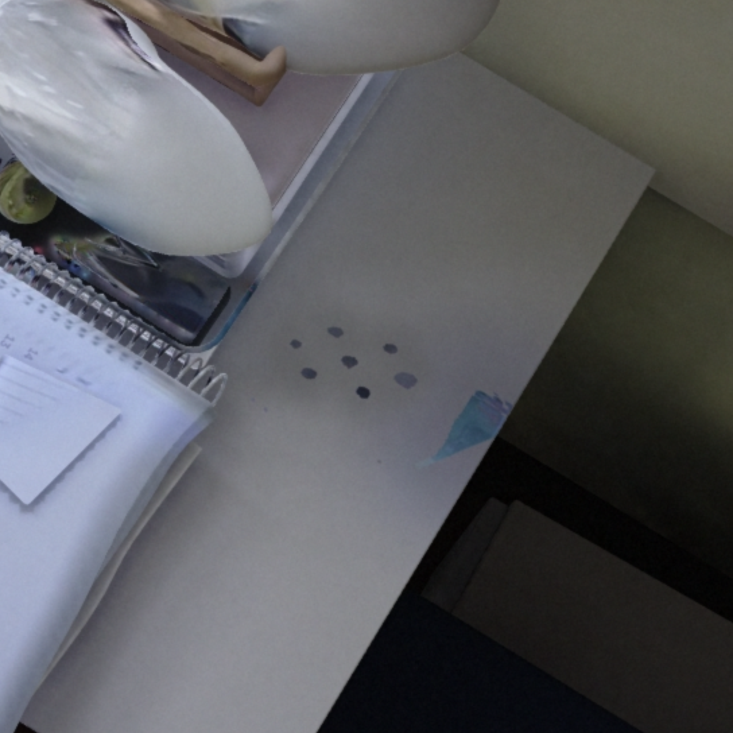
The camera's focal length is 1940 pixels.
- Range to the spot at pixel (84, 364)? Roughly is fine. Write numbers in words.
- One hundred one centimetres.
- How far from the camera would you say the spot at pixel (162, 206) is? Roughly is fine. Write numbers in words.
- Ninety-six centimetres.
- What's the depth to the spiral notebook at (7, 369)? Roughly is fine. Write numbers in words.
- One hundred centimetres.
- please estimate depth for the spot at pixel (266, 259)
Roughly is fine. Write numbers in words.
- One hundred ten centimetres.
